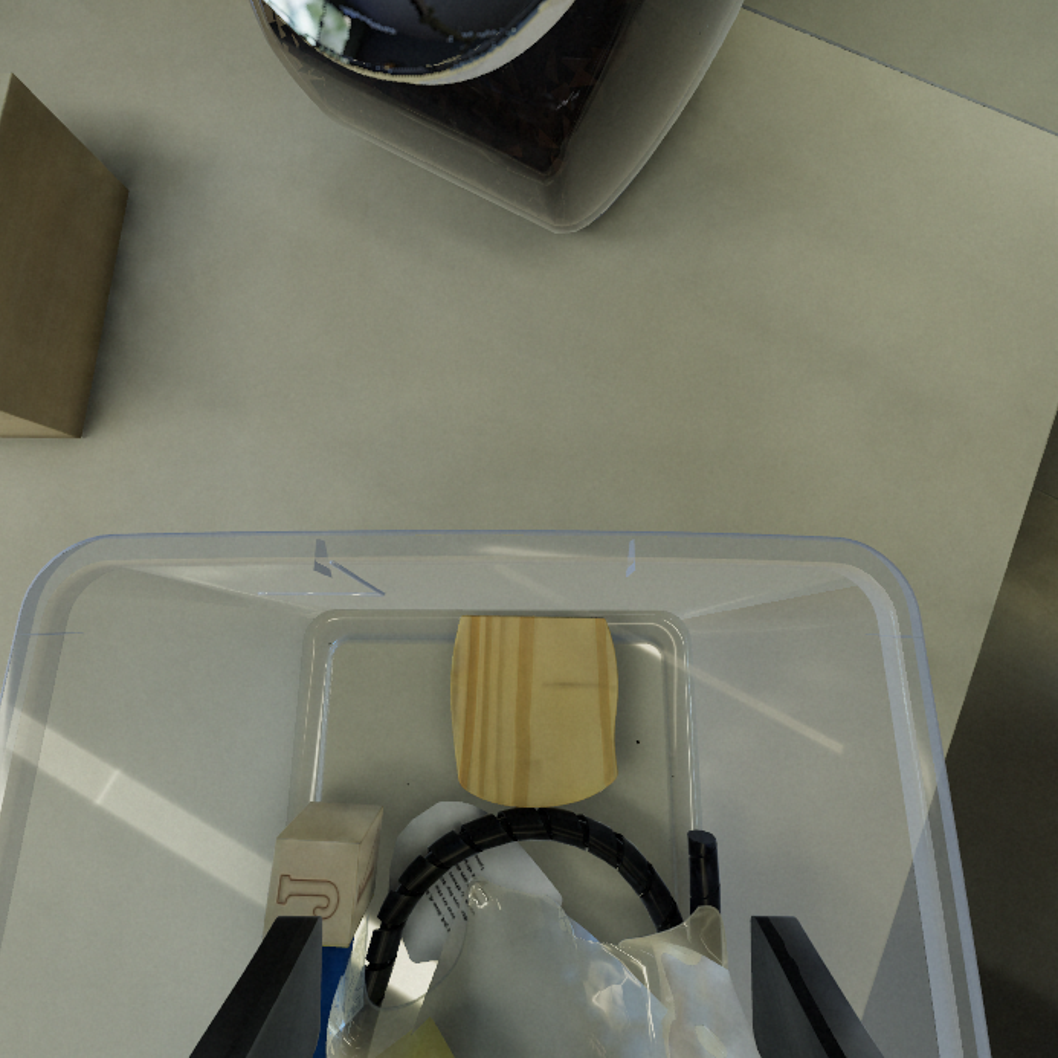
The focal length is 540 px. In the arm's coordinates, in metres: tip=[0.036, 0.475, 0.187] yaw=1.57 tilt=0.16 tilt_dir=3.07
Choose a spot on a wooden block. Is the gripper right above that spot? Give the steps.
Wooden block: at (533, 672)
Going straight down, the gripper lands at: (530, 761)
Gap right in the picture ~ 0.001 m
Gap up in the picture ~ 0.032 m
Picture right, in the arm's axes = (cos(yaw), sin(yaw)) = (cos(1.57), sin(1.57)) = (0.001, 1.000)
Picture up, in the arm's axes = (-sin(yaw), cos(yaw)) = (-1.000, 0.001)
Move = gap right * picture right + gap up * picture up = 0.001 * (0.001, 1.000) + 0.032 * (-1.000, 0.001) = (-0.032, 0.001) m
Goal = tip + move = (0.036, 0.475) + (-0.032, 0.001) = (0.004, 0.476) m
Length of the move = sqrt((-0.032)**2 + 0.001**2) = 0.032 m
Lined up (within 0.02 m)? 0.032 >= 0.02, so no
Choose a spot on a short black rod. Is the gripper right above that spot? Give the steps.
Short black rod: at (701, 881)
Going straight down, the gripper lands at: (530, 761)
Gap right in the picture ~ 0.060 m
Gap up in the picture ~ -0.037 m
Picture right, in the arm's axes = (cos(yaw), sin(yaw)) = (cos(1.57), sin(1.57)) = (0.001, 1.000)
Picture up, in the arm's axes = (-sin(yaw), cos(yaw)) = (-1.000, 0.001)
Move = gap right * picture right + gap up * picture up = 0.060 * (0.001, 1.000) + (-0.037) * (-1.000, 0.001) = (0.037, 0.060) m
Goal = tip + move = (0.036, 0.475) + (0.037, 0.060) = (0.073, 0.535) m
Length of the move = sqrt(0.037**2 + 0.060**2) = 0.070 m
Lined up (within 0.02 m)? 0.070 >= 0.02, so no
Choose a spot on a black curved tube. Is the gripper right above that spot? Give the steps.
Black curved tube: at (417, 884)
Going straight down, the gripper lands at: (530, 761)
Gap right in the picture ~ -0.040 m
Gap up in the picture ~ -0.039 m
Picture right, in the arm's axes = (cos(yaw), sin(yaw)) = (cos(1.57), sin(1.57)) = (0.001, 1.000)
Picture up, in the arm's axes = (-sin(yaw), cos(yaw)) = (-1.000, 0.001)
Move = gap right * picture right + gap up * picture up = -0.040 * (0.001, 1.000) + (-0.039) * (-1.000, 0.001) = (0.039, -0.040) m
Goal = tip + move = (0.036, 0.475) + (0.039, -0.040) = (0.075, 0.435) m
Length of the move = sqrt(0.039**2 + (-0.040)**2) = 0.056 m
Lined up (within 0.02 m)? 0.056 >= 0.02, so no
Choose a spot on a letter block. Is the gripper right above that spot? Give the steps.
Letter block: at (341, 875)
Going straight down, the gripper lands at: (530, 761)
Gap right in the picture ~ -0.062 m
Gap up in the picture ~ -0.027 m
Picture right, in the arm's axes = (cos(yaw), sin(yaw)) = (cos(1.57), sin(1.57)) = (0.001, 1.000)
Picture up, in the arm's axes = (-sin(yaw), cos(yaw)) = (-1.000, 0.001)
Move = gap right * picture right + gap up * picture up = -0.062 * (0.001, 1.000) + (-0.027) * (-1.000, 0.001) = (0.027, -0.062) m
Goal = tip + move = (0.036, 0.475) + (0.027, -0.062) = (0.063, 0.413) m
Length of the move = sqrt(0.027**2 + (-0.062)**2) = 0.068 m
Lined up (within 0.02 m)? 0.068 >= 0.02, so no
